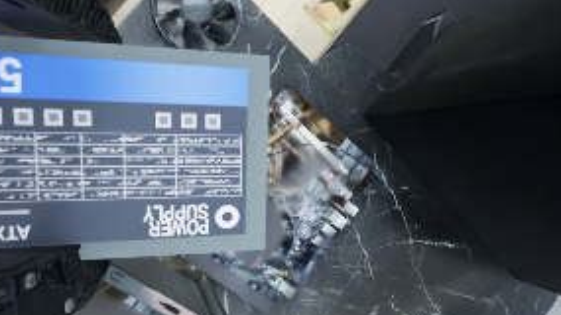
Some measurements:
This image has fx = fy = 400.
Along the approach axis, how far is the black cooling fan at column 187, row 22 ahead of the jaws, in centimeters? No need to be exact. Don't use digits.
twenty-five centimetres
